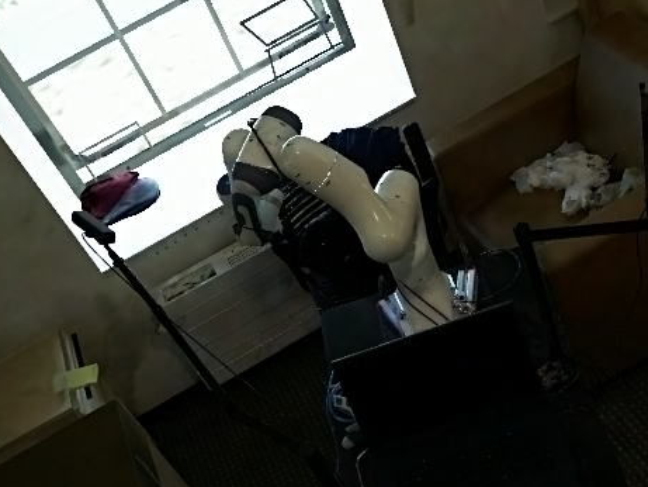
Prompt: Are the camera and the laptop at (468,460) separated by more than 1.1 m? True or false?
Response: True

Prompt: Are the camera and pixel (315,358) separated by more than 6 m? True or false?
Response: False

Prompt: Are the camera and pixel (451,21) separated by more than 5 m? True or false?
Response: False

Prompt: Are the camera and pixel (591,4) separated by more than 1 m? True or false?
Response: True

Prompt: Are the camera and pixel (52,228) separated by more than 5 m? True or false?
Response: False

Prompt: Are the camera and pixel (208,407) separated by more than 8 m? True or false?
Response: False

Prompt: At what distance from the camera does pixel (498,141) appear? Roughly is fine.
Response: 3.0 m

Prompt: Depth to pixel (24,192), please. Roughly is fine.
Response: 2.7 m

